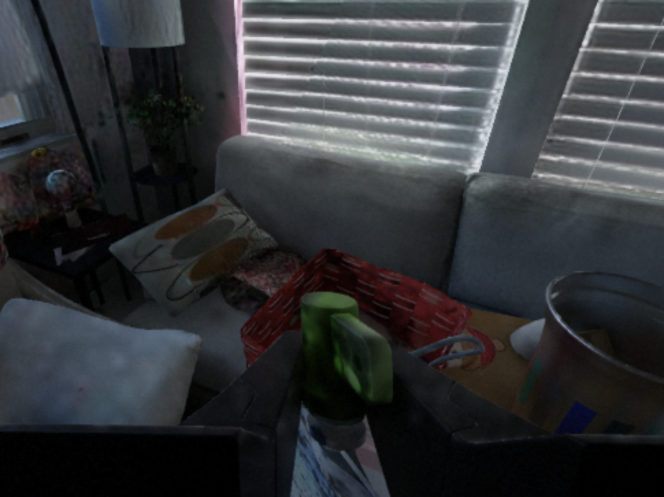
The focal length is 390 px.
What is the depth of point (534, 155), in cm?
116.3
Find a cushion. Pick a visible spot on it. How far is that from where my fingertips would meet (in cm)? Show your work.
Where the fingertips would meet: at (324, 349), depth ≈ 11.1 cm
Cushion: at (163, 247), depth ≈ 114.3 cm
Forward = object depth - fingertip depth = 114.3 - 11.1 = 103.2 cm
Right of the fingertips ≈ -36.1 cm
Down from the fingertips ≈ -5.2 cm
Total distance = sqrt(forward^2 + right^2 + down^2) = sqrt(103.2^2 + (-36.1)^2 + (-5.2)^2) = 109.5 cm
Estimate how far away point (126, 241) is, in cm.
110.4
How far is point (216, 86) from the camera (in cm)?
152.4
